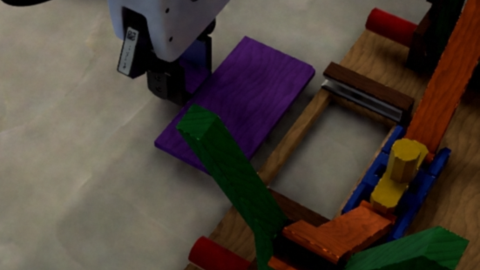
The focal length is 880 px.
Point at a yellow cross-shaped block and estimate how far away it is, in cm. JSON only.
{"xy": [403, 160], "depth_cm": 57.9}
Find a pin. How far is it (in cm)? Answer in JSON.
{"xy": [233, 266], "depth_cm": 54.8}
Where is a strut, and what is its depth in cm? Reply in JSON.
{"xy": [327, 244], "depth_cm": 45.3}
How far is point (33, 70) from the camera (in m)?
0.713
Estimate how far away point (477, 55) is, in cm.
61.5
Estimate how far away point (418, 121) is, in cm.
62.9
